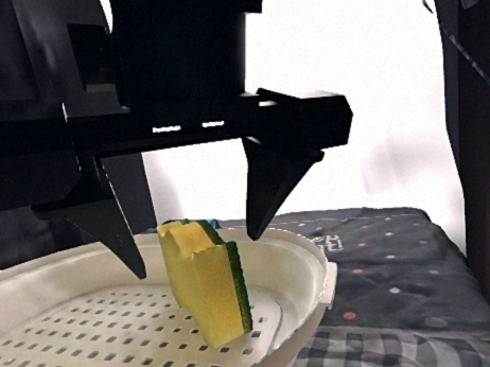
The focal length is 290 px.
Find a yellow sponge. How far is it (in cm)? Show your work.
Position in the image: (186, 248)
Opposite edges: (192, 222), (223, 344)
Size in pixels = √((223 − 192)² + (344 − 222)²) = 126 px
True size ≈ 8.5 cm
Depth = focal length × true size ÷ size in pixels = 290 × 8.5 ÷ 126 = 19.6 cm
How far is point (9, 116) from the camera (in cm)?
10.2
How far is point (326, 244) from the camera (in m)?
0.359
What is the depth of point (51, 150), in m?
0.099
